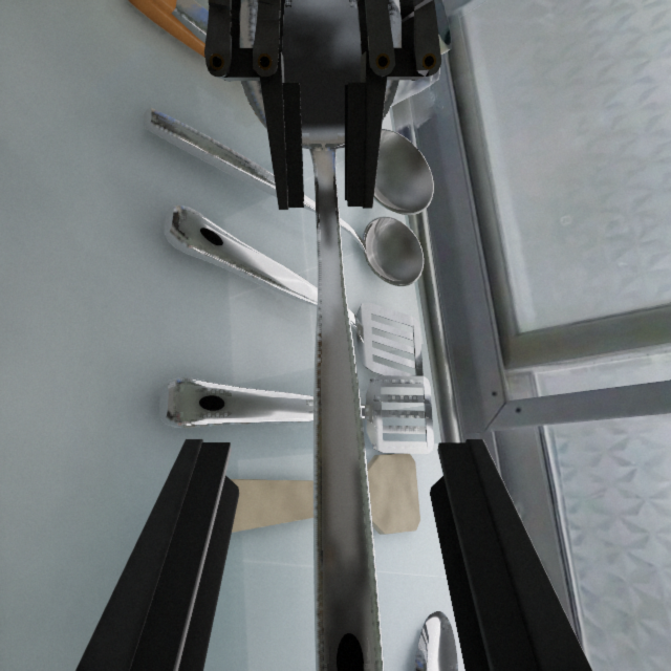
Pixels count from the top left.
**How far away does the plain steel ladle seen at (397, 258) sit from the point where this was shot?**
512 mm, roughly.

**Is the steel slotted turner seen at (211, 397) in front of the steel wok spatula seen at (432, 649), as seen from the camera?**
yes

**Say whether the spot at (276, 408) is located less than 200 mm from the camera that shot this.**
no

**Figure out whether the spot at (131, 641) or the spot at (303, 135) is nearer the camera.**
The spot at (131, 641) is the nearer one.

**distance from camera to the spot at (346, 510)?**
Roughly 181 mm from the viewpoint.

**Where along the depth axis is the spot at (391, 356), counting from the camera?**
It's about 459 mm away.

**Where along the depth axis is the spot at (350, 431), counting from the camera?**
About 189 mm from the camera.

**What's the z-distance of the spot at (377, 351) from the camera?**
447 mm from the camera.

